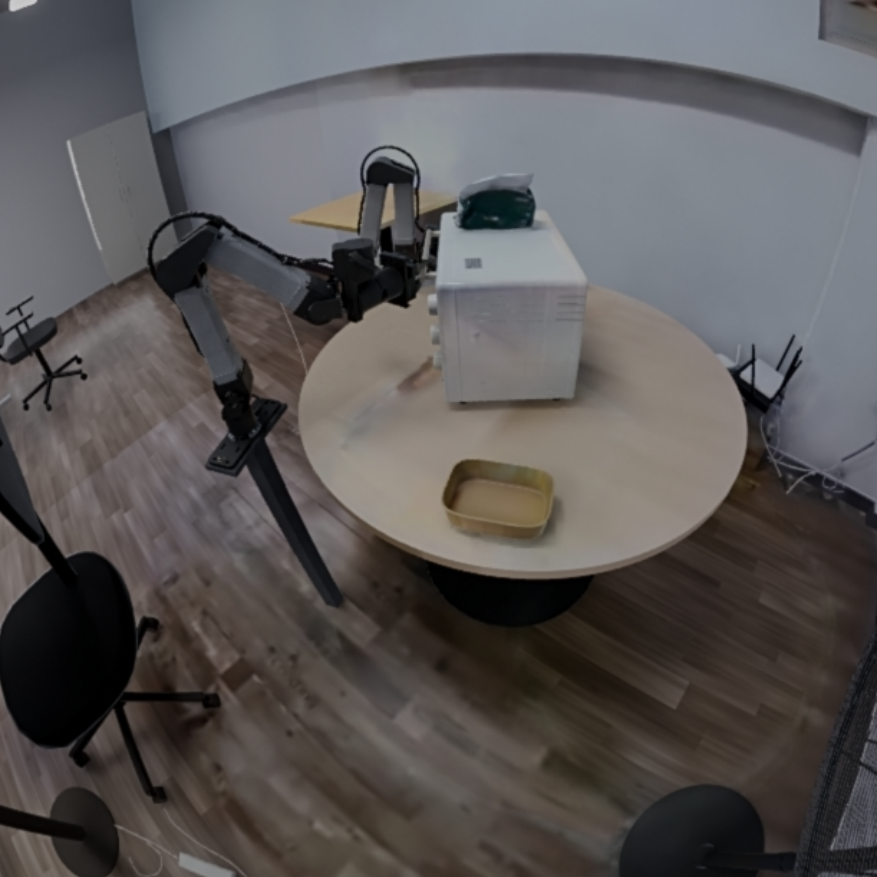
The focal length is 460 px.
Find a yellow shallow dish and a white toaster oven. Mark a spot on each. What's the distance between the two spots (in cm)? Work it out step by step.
Yellow shallow dish: at (482, 485), depth ≈ 76.1 cm
White toaster oven: at (526, 332), depth ≈ 78.4 cm
Difference in the image plane ≈ 27.5 cm
Depth difference = 78.4 − 76.1 = 2.3 cm
Distance = √(difference in the image plane² + depth difference²) = √(27.5² + 2.3²) = 27.6 cm
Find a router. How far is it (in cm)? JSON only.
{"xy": [762, 402], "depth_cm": 142.8}
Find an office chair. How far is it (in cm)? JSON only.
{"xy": [49, 629], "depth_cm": 78.6}
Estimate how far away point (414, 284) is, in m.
0.81
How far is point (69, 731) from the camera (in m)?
0.61
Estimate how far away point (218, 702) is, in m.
1.09
